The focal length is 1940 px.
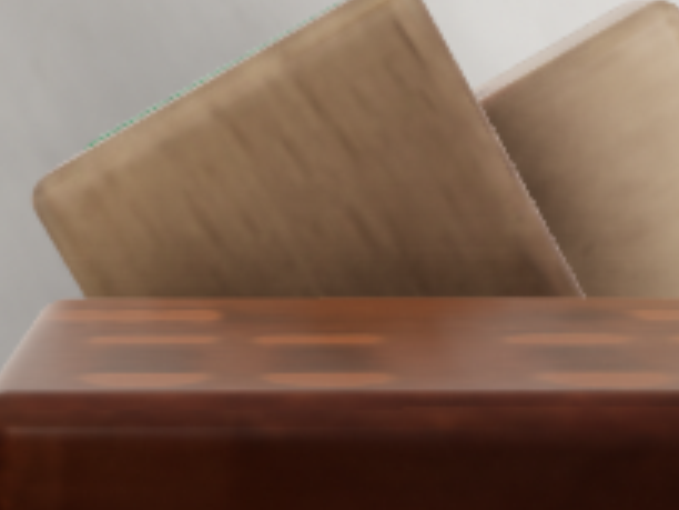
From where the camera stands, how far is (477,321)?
0.111 metres

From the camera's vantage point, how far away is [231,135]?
0.443 ft

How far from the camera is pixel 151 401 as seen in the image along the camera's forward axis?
9.0cm

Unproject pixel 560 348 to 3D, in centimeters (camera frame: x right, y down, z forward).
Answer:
(1.2, 0.5, 10.3)

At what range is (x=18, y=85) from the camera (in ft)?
0.803

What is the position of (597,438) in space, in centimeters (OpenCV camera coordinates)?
(1.2, 0.9, 9.0)

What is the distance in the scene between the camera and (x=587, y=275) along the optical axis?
0.505 ft

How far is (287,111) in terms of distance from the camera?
0.135 metres

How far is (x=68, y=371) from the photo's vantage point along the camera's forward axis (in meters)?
0.096

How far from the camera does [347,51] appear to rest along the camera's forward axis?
0.134 m

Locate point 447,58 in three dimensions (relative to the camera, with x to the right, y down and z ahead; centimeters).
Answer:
(0.7, -1.4, 13.5)

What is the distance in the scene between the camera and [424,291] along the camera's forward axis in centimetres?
13.7
